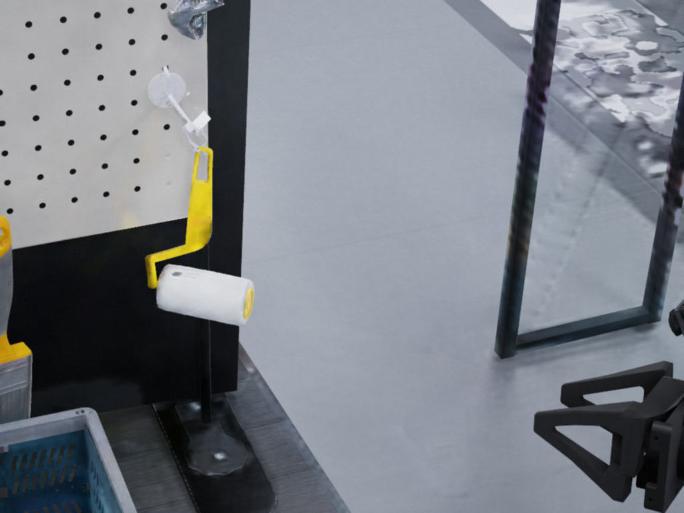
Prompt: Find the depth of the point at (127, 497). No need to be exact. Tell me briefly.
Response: Close to 1.3 m.

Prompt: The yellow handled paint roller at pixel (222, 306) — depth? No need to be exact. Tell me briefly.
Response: It's 1.4 m away.

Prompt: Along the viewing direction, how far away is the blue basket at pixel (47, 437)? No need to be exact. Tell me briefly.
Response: Roughly 1.4 m.

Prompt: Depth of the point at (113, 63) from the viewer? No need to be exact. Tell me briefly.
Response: Roughly 1.4 m.

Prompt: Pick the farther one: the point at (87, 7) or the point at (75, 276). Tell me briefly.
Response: The farther one is the point at (75, 276).

